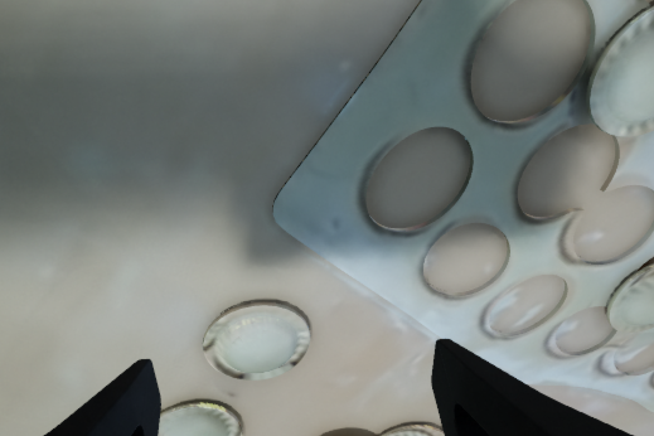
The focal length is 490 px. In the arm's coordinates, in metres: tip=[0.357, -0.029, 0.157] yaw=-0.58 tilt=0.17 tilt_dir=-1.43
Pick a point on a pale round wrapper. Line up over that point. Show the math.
Pale round wrapper: pixel (629, 314)
Going straight down, the gripper lands at: (256, 194)
Offset right in the image: about 0.180 m
Offset up in the image: about -0.089 m
Image right, in the arm's axes = (cos(yaw), sin(yaw)) = (cos(-0.58), sin(-0.58)) = (0.836, -0.548)
Image up, in the arm's axes = (-sin(yaw), cos(yaw)) = (0.548, 0.836)
Move = offset right * image right + offset up * image up = 0.180 * (0.836, -0.548) + (-0.089) * (0.548, 0.836) = (0.102, -0.173) m
New position = tip + move = (0.357, -0.029) + (0.102, -0.173) = (0.459, -0.202) m
Length of the move = sqrt(0.102^2 + (-0.173)^2) = 0.201 m
Lined up before moving (within 0.02 m)? 0.201 >= 0.02, so no
